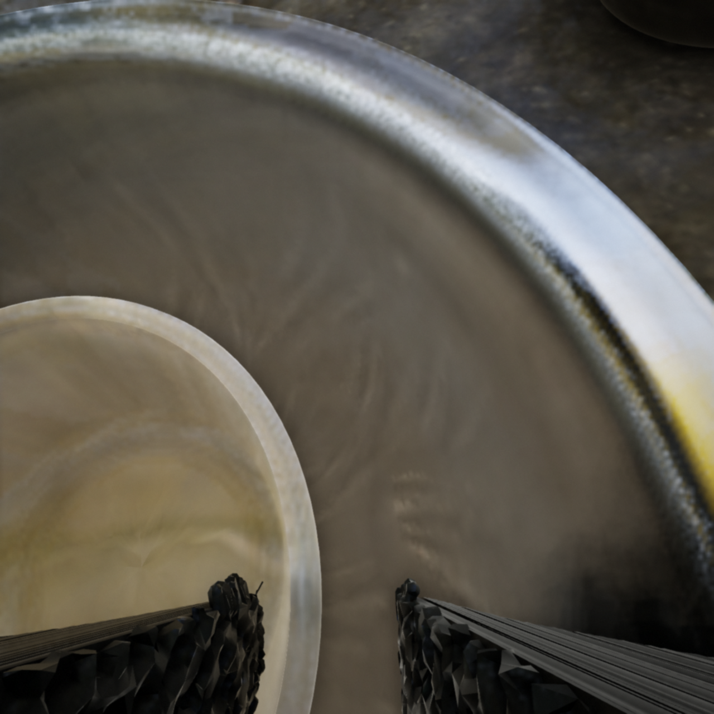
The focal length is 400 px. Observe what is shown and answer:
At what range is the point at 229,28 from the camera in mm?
70

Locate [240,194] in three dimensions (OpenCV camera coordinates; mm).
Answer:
(-26, -36, 89)

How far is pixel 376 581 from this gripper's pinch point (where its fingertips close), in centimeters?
2.7

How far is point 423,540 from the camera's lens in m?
0.084

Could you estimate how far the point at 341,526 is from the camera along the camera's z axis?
100 mm

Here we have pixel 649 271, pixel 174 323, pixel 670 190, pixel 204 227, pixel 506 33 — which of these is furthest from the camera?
pixel 506 33

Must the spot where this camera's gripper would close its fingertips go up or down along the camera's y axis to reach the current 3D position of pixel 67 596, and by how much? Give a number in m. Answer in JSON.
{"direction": "down", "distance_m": 0.017}

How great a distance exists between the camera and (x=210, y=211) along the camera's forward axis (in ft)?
0.317

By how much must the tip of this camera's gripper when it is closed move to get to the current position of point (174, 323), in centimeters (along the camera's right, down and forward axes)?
(-3.1, -5.3, 1.3)

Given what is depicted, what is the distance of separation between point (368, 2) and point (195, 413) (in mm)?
204

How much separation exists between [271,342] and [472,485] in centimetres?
6.6

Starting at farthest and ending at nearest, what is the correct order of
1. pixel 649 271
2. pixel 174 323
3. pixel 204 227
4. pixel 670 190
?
pixel 670 190
pixel 204 227
pixel 174 323
pixel 649 271

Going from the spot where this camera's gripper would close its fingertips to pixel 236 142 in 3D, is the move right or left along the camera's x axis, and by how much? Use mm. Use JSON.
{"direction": "left", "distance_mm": 20}

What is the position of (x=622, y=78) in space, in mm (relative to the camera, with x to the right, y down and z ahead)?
(99, -103, 148)

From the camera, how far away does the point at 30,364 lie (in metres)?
0.096

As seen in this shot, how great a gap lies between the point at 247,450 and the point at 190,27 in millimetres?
89

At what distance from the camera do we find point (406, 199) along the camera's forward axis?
6.2cm

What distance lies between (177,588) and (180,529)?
1.4 centimetres

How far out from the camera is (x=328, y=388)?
10.4cm

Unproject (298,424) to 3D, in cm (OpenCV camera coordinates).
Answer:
(-1.6, 1.9, 11.0)

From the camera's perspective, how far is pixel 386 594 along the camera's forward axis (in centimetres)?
8.8

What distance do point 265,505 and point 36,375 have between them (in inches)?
2.57

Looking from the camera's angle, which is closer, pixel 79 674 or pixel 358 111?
pixel 79 674

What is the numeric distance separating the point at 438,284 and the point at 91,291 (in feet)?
0.344

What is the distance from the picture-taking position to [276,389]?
113mm

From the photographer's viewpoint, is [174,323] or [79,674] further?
[174,323]

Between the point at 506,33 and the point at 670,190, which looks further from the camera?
the point at 506,33
